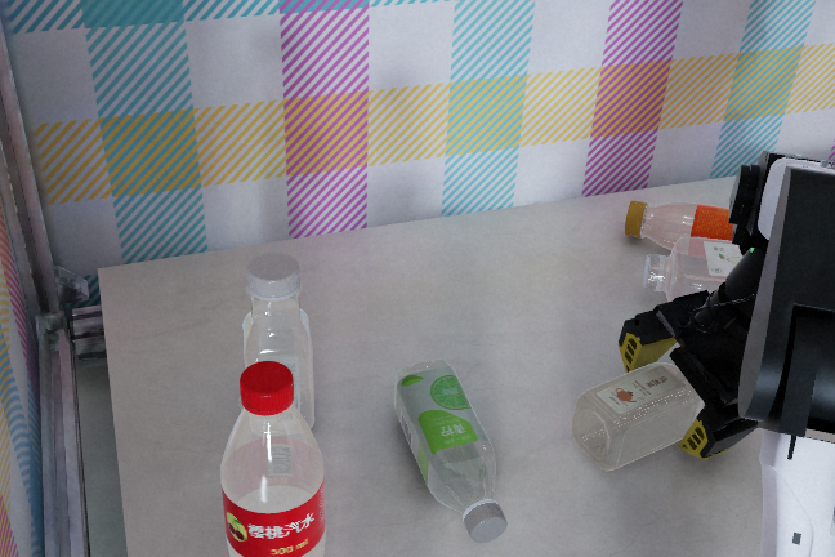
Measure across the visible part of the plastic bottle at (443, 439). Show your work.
Physical size ≈ 6.3 cm
Opposite edges: (413, 453), (480, 424)
Size in pixels = √((480 - 413)² + (453 - 424)²) = 73 px
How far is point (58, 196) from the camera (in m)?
0.981
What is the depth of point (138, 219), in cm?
102.4
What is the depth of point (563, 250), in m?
1.107
